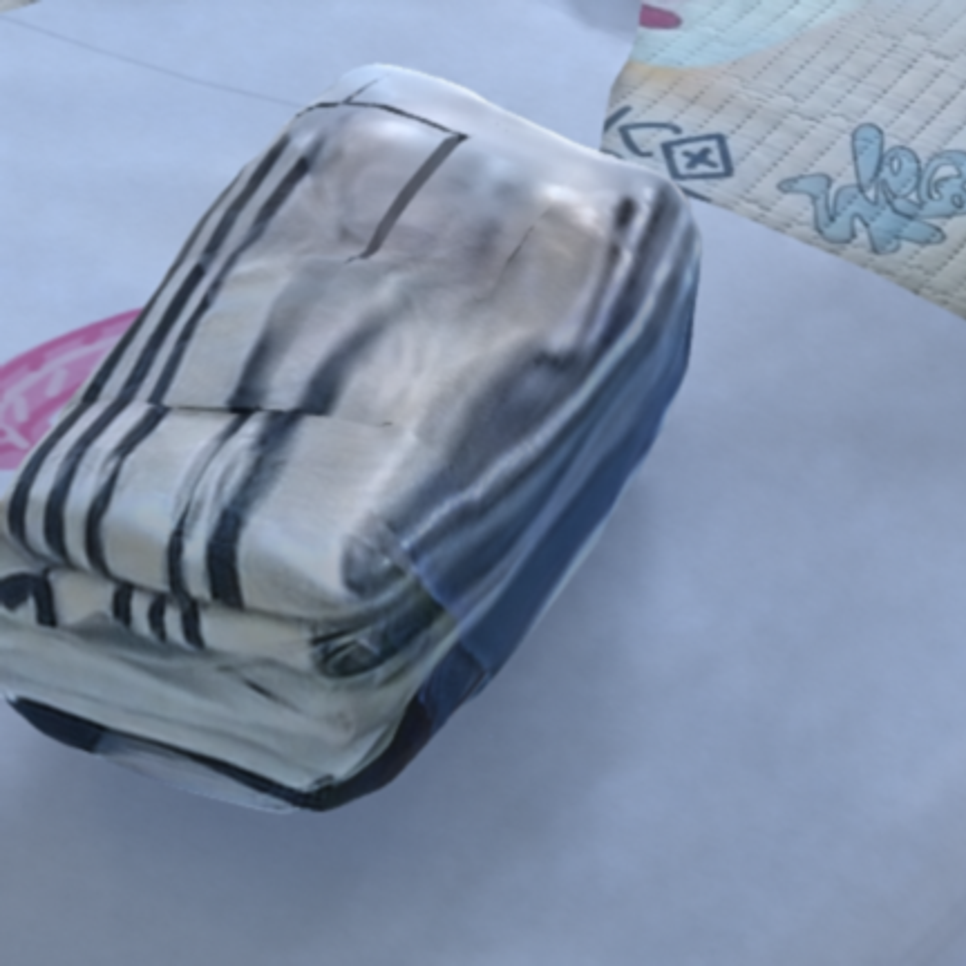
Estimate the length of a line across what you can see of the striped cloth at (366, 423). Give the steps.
True size: about 27.3 cm
Edge pixels: (117, 764), (572, 143)
Size in the image = sqrt((572 - 117)^2 + (764 - 143)^2) = 770 px
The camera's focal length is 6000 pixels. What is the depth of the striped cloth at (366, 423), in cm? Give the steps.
Depth = focal length * true size / size in the image = 6000 * 27.3 / 770 = 212.7 cm
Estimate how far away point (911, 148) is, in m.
2.34
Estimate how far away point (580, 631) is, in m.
2.11
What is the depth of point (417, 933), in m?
1.98
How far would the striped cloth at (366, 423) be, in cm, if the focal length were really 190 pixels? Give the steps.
Depth = focal length * true size / size in the image = 190 * 27.3 / 770 = 6.7 cm
